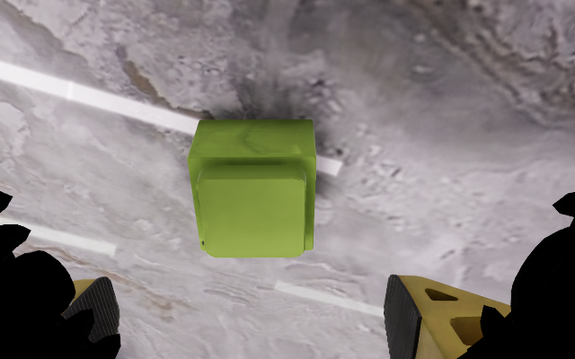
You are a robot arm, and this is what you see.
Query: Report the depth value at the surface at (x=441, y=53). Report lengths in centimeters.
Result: 12.1 cm
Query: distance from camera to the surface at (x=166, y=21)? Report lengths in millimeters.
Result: 116 mm
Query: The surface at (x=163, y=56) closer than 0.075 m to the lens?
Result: No
